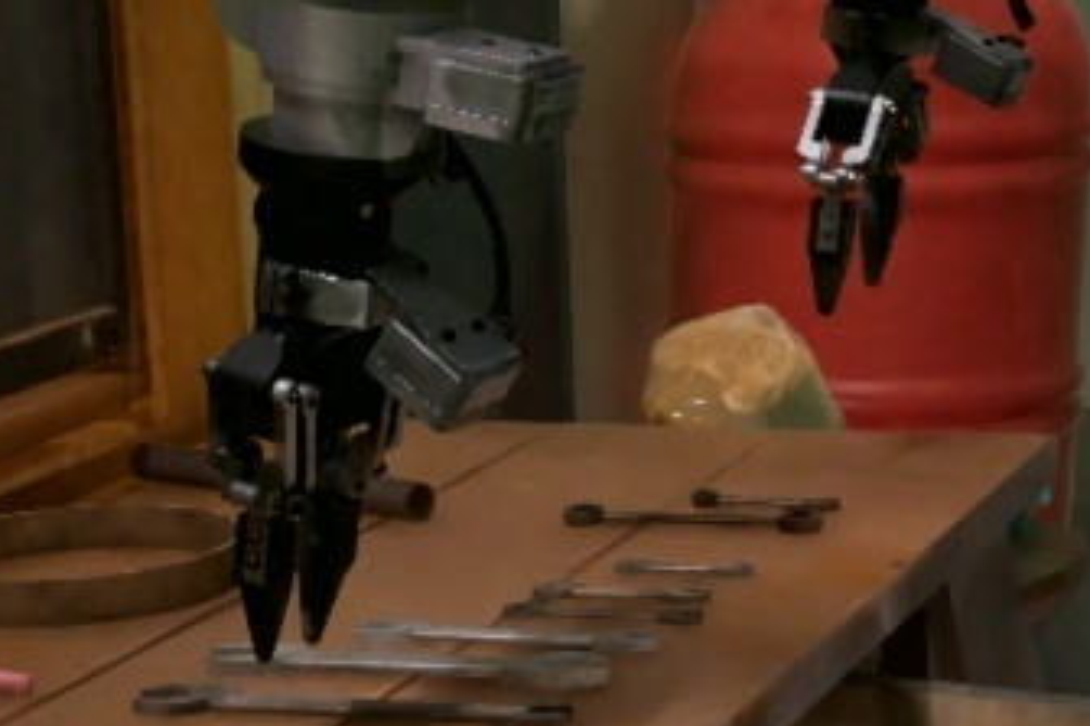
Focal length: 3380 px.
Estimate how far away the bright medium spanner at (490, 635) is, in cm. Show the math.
Actual span ≈ 13.5 cm
Edge pixels: (355, 630), (657, 642)
Span in the image = √((657 − 355)² + (642 − 630)²) = 302 px
Depth = focal length × actual span ÷ span in the image = 3380 × 13.5 ÷ 302 = 151.1 cm
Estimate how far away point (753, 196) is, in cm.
227.5
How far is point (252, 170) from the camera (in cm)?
120.7
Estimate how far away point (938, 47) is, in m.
1.727
